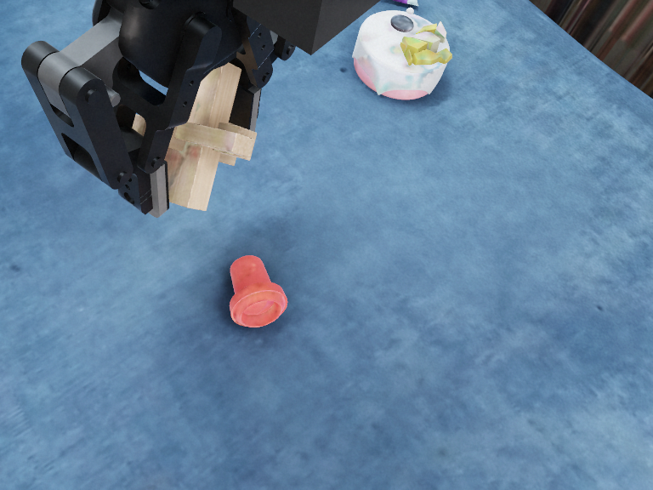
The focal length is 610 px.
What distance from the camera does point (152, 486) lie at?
0.284m

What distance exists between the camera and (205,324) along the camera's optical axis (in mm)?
333

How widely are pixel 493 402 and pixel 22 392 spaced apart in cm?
24.7

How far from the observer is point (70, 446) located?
0.287m

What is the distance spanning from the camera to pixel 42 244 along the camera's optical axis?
13.39 inches

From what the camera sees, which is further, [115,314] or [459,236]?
[459,236]

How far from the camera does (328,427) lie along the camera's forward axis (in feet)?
1.033

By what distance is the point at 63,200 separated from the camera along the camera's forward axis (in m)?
0.358

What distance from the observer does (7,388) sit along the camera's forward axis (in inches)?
11.63

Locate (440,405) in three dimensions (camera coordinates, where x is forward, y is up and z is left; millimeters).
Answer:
(333, -88, -63)

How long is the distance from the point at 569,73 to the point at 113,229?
0.396 m

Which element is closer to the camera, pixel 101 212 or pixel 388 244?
pixel 101 212

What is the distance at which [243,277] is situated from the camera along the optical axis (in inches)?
12.92

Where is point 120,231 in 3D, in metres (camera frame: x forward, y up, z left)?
(0.354, 0.008, 0.120)

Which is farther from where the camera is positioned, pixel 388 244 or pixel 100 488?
pixel 388 244

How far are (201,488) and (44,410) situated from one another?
0.085 metres

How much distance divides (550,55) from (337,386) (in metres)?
0.366
